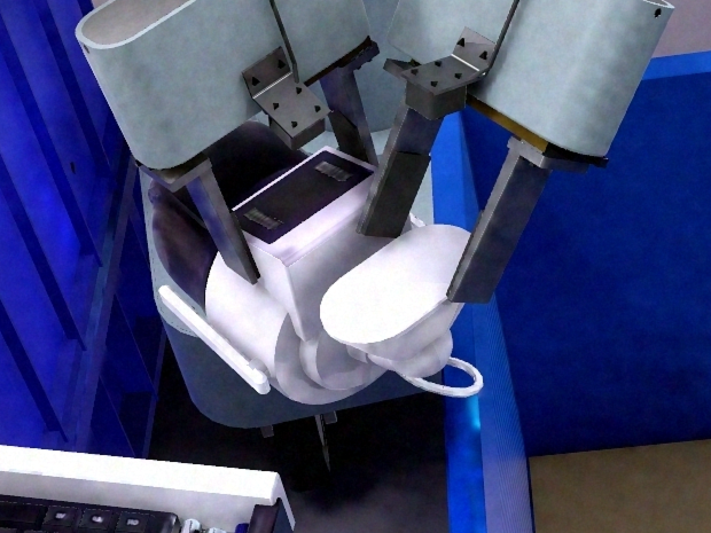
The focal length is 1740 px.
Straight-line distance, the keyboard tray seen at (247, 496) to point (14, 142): 2.5 feet.
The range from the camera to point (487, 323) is 4.5 feet.
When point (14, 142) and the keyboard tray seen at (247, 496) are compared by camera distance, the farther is point (14, 142).
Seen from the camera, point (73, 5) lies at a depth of 6.2 feet.
